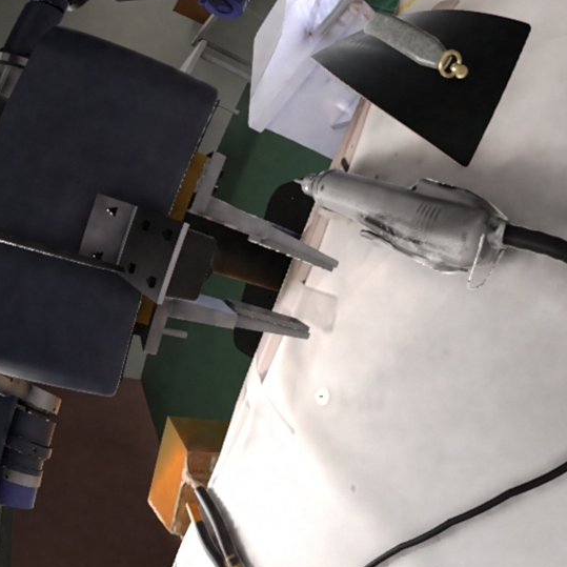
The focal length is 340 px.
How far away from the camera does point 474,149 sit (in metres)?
0.189

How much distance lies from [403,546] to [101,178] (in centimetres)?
24.7

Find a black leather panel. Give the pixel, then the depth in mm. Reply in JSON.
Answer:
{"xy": [385, 53], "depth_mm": 249}

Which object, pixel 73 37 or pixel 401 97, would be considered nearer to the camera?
pixel 73 37

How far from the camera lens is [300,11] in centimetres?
78.3

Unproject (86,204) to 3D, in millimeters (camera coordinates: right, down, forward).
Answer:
(-76, -31, 115)

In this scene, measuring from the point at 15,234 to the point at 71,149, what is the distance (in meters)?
0.039

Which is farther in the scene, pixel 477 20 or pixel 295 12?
pixel 295 12

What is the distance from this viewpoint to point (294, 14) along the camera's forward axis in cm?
81.7

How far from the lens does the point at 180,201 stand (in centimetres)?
13.7

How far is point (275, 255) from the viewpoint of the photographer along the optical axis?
776 mm

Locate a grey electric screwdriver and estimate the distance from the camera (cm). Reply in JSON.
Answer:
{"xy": [437, 230], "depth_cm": 17.1}

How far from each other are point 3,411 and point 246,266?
57.3cm

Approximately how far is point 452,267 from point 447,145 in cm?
9.5

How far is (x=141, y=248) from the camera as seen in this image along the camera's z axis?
11.4 centimetres

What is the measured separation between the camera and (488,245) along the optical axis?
15.2 cm

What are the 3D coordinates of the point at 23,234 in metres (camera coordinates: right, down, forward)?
(-0.100, -0.021, 0.104)

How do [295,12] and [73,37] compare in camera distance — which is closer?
[73,37]

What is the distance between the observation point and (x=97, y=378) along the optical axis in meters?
0.131
